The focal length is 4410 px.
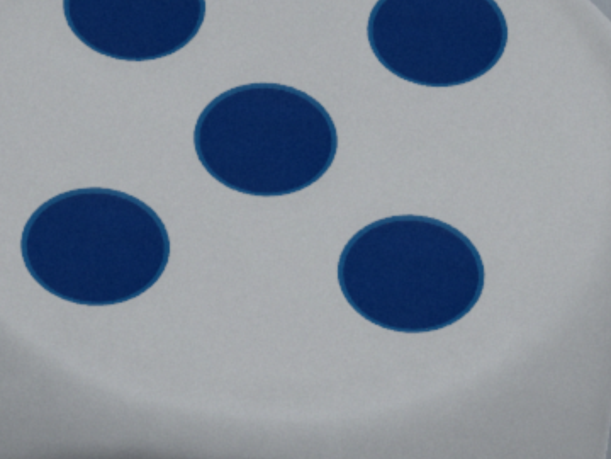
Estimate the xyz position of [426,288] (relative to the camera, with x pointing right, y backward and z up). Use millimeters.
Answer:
(13, -469, -6)

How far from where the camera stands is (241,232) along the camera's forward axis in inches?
18.57

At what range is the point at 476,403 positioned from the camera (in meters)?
0.462

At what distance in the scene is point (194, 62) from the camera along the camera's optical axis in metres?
0.485

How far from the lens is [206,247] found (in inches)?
18.52

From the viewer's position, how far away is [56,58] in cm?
48.4

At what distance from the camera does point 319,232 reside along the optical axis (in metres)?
0.472

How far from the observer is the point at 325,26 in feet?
1.604

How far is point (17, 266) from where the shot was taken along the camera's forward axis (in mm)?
467

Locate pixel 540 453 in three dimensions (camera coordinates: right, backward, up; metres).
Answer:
(0.025, -0.467, -0.024)

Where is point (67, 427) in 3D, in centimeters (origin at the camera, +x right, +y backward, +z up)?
(-2.5, -46.0, -2.1)

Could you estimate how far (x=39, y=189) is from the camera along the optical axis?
0.473 metres
